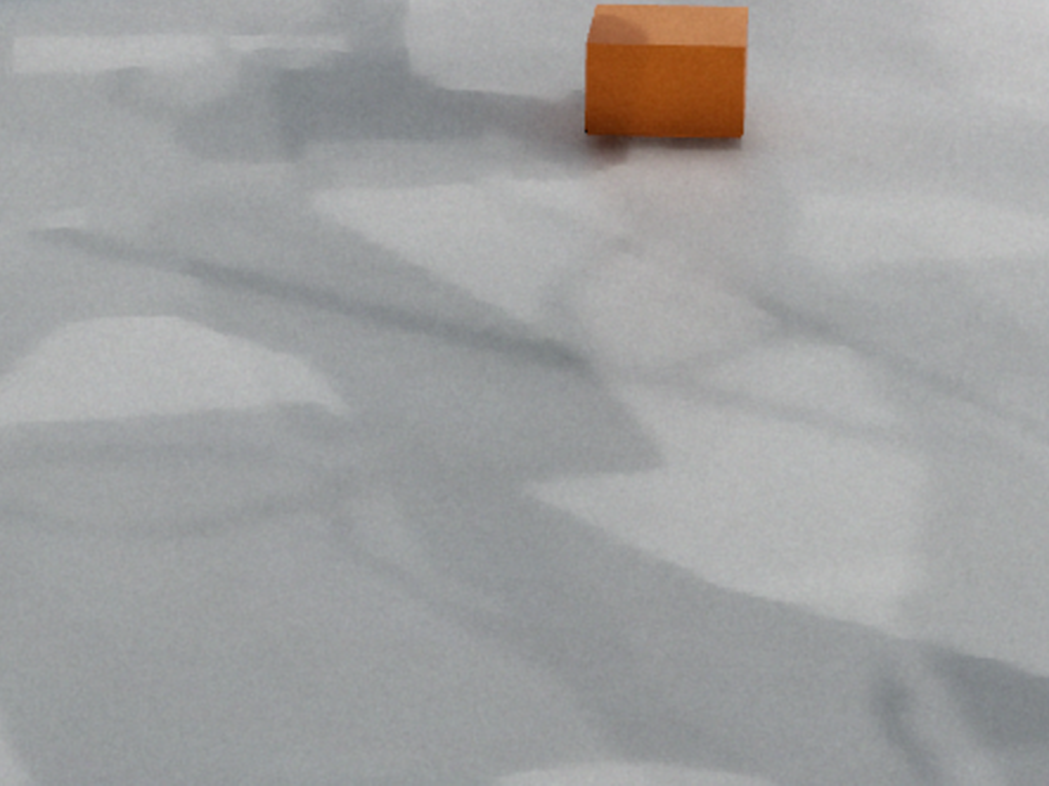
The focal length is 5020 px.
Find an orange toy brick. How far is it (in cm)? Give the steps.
Pixel: (647, 65)
Edge pixels: (584, 71), (748, 71)
Size in pixels = 748 - 584 = 164 px
True size ~ 1.6 cm
Depth = focal length * true size / size in pixels = 5020 * 1.6 / 164 = 49.0 cm
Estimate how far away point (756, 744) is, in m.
0.33
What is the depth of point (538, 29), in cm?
55.9
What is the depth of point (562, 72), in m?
0.54
